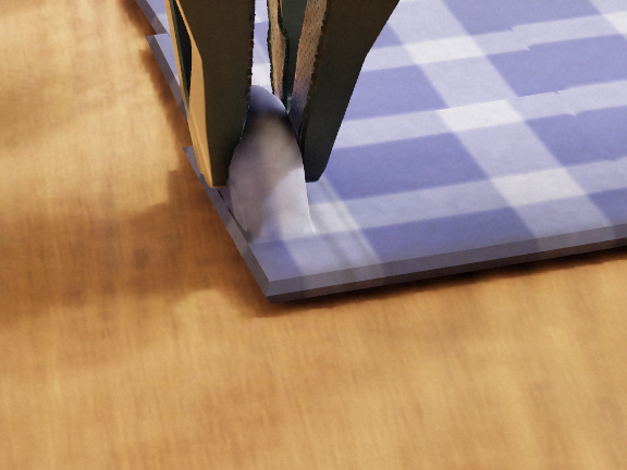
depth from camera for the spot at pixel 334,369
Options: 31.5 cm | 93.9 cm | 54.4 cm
54.4 cm
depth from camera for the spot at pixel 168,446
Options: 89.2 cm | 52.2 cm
52.2 cm
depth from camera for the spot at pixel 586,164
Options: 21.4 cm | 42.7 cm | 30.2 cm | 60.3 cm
60.3 cm
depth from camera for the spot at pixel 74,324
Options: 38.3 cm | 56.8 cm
56.8 cm
